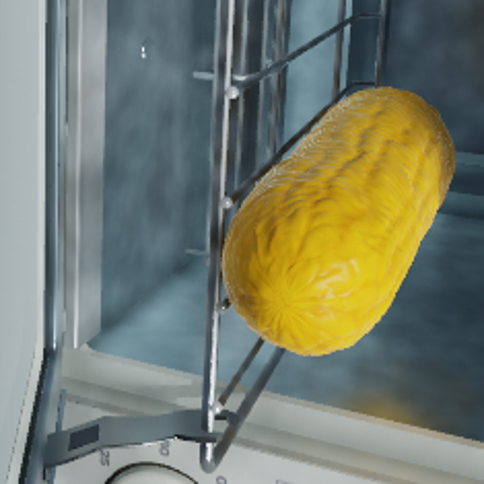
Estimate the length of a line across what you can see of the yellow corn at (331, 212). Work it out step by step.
Actual size ≈ 3.7 cm
Endpoints: (263, 176), (413, 256)
Size in pixels = sqrt((413 - 263)^2 + (256 - 176)^2) = 170 px
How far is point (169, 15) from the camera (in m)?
0.319
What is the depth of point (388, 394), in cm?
27.3
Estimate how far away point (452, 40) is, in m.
0.441
